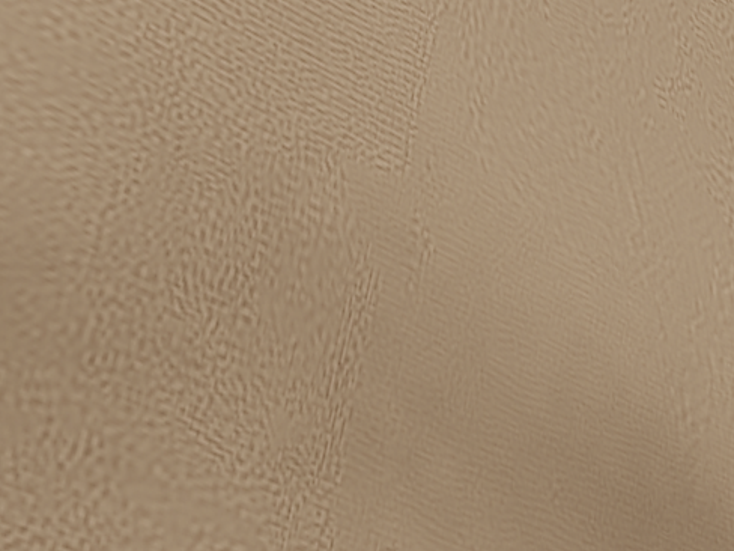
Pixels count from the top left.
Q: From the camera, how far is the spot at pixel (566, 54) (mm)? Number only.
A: 409
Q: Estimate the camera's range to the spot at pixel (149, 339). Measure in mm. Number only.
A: 316
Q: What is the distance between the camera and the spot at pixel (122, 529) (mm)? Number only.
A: 305
